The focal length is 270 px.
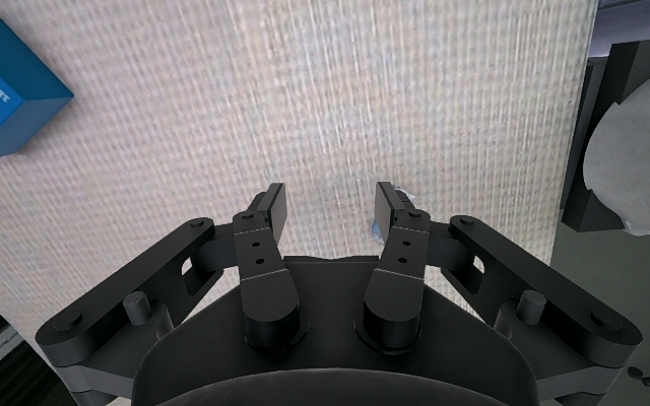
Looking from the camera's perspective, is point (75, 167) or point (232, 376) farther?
point (75, 167)

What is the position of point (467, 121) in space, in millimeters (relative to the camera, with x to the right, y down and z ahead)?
(133, -76, 256)

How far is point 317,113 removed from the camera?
255 millimetres

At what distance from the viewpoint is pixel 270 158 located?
0.899 feet

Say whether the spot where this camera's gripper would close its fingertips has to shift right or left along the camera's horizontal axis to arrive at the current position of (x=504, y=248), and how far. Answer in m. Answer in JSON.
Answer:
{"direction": "right", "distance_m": 0.055}

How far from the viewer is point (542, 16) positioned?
22.1 cm

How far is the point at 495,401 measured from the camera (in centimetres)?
2.9

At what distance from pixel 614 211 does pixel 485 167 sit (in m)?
0.129

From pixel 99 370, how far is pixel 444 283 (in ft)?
1.130

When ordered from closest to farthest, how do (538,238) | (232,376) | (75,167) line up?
(232,376) → (75,167) → (538,238)

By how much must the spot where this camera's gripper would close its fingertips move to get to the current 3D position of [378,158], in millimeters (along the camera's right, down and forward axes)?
(50, -43, 119)

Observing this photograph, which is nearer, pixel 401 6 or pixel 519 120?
pixel 401 6

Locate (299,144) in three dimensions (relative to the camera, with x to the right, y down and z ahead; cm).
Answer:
(-2.5, -5.7, 26.7)

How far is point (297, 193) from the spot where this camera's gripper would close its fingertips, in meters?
0.140

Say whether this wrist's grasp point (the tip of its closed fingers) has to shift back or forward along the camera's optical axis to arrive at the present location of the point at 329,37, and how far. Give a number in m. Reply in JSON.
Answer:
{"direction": "forward", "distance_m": 0.076}

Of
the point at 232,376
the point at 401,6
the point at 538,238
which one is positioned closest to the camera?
the point at 232,376

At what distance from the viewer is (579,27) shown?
0.733ft

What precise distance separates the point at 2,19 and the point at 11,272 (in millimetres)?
290

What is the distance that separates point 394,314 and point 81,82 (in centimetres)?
32.8

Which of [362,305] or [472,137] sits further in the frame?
[472,137]

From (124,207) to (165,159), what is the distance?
7.9 centimetres

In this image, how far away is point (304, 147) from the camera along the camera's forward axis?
0.269 meters

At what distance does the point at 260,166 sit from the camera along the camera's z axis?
0.278m

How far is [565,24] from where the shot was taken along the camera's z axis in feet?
0.731

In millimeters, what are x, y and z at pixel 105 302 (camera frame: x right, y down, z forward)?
(-56, 26, 70)

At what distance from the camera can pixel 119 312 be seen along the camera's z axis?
70mm

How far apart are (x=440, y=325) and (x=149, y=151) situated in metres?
0.301
